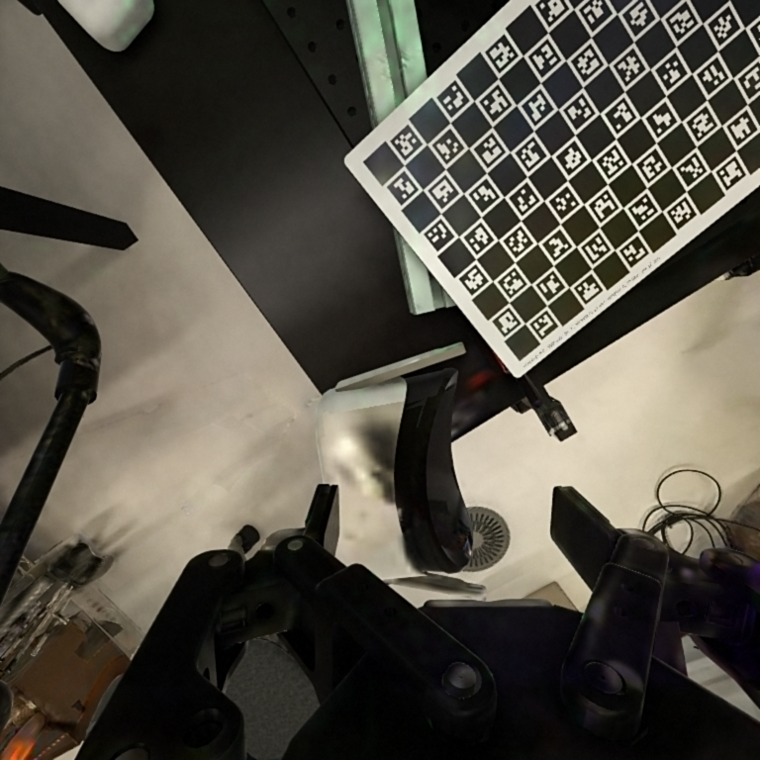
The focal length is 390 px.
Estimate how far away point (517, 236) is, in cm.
27.5
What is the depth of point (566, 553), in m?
0.14
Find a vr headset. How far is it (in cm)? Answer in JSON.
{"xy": [400, 438], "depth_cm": 27.7}
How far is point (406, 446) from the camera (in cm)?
27.6
